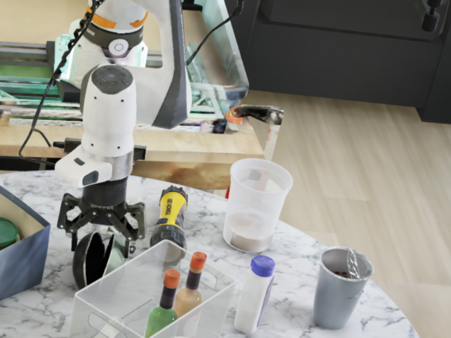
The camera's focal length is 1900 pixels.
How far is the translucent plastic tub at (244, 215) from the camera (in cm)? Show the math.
Actual size ≈ 17.1 cm
Edges: (252, 252), (263, 159)
Size in pixels = √((263 − 252)² + (252 − 159)²) = 94 px
Depth = focal length × actual size / size in pixels = 1900 × 17.1 / 94 = 345.6 cm
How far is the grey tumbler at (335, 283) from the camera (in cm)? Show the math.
Actual size ≈ 14.4 cm
Edges: (315, 322), (354, 249)
Size in pixels = √((354 − 315)² + (322 − 249)²) = 83 px
Depth = focal length × actual size / size in pixels = 1900 × 14.4 / 83 = 329.6 cm
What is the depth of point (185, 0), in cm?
405.5
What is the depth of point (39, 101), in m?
3.565
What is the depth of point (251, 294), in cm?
320.0
